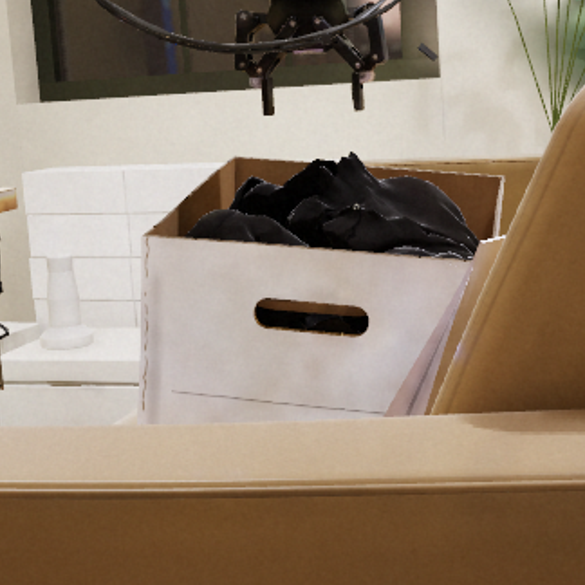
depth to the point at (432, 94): 10.1 ft
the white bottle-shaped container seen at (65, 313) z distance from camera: 10.1 ft
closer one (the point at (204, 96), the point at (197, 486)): The point at (197, 486)
